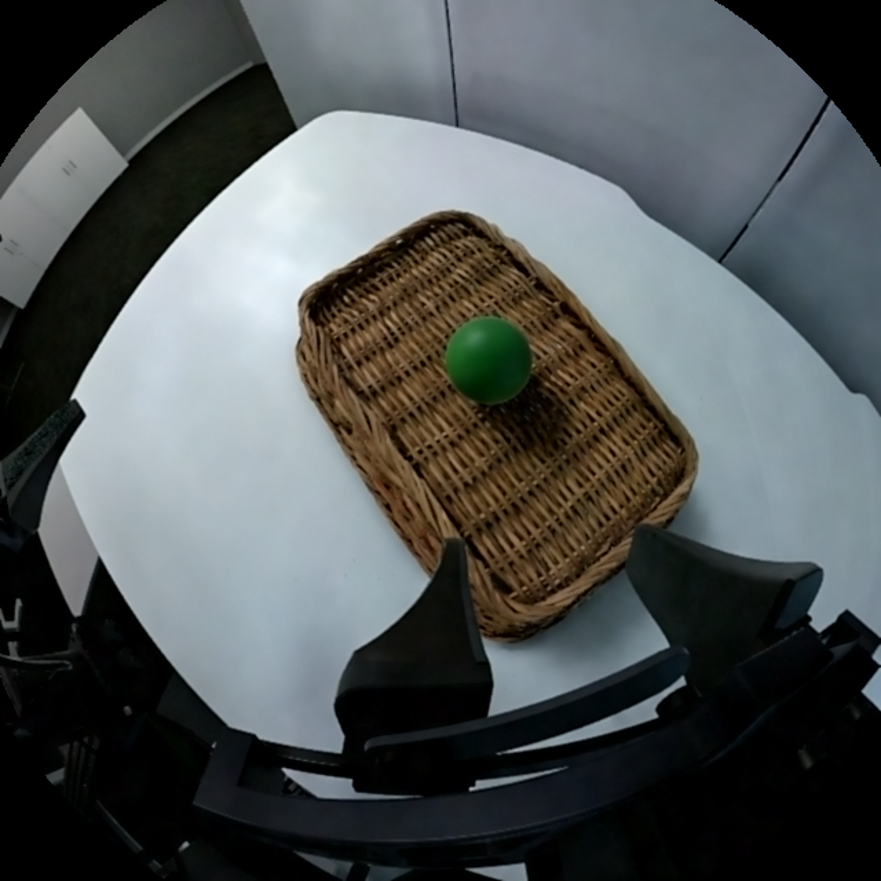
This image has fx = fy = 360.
[INFO] the green ball at 483,364 width (centimeters): 4
